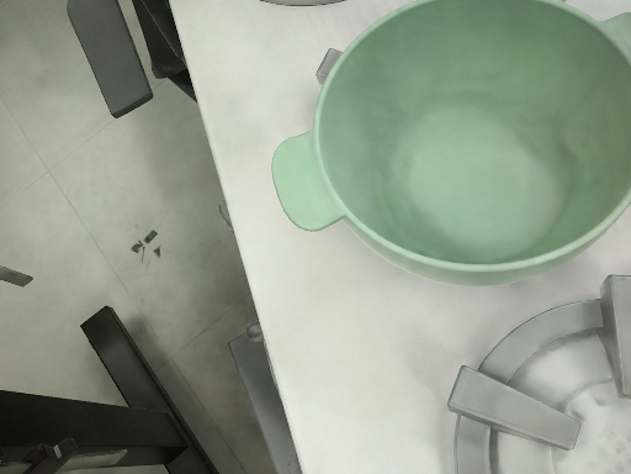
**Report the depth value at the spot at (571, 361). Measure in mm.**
246

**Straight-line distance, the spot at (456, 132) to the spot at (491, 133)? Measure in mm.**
15

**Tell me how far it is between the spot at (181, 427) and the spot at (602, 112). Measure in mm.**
1021

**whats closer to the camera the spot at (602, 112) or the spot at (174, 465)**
spot at (602, 112)

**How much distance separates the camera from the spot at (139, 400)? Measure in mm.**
1136

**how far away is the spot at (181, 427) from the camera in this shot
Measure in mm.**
1102

